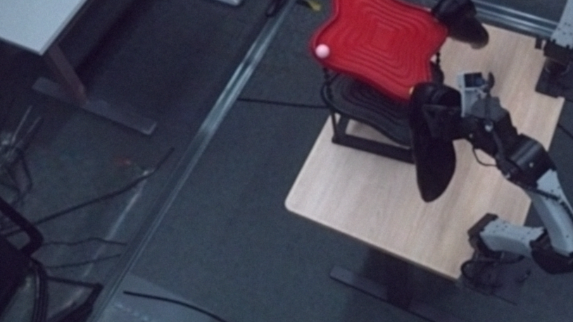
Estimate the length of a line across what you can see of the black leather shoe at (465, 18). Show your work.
Real size ≈ 9.0 cm
Edge pixels: (448, 30), (477, 10)
Size in the image = sqrt((477 - 448)^2 + (30 - 10)^2) = 35 px
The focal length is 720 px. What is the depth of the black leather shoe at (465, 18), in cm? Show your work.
Depth = focal length * real size / size in the image = 720 * 9.0 / 35 = 185.1 cm
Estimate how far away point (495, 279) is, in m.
1.780
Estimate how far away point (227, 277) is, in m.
2.597
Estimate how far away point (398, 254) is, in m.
1.859
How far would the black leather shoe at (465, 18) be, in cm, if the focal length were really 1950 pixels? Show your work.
Depth = focal length * real size / size in the image = 1950 * 9.0 / 35 = 501.4 cm
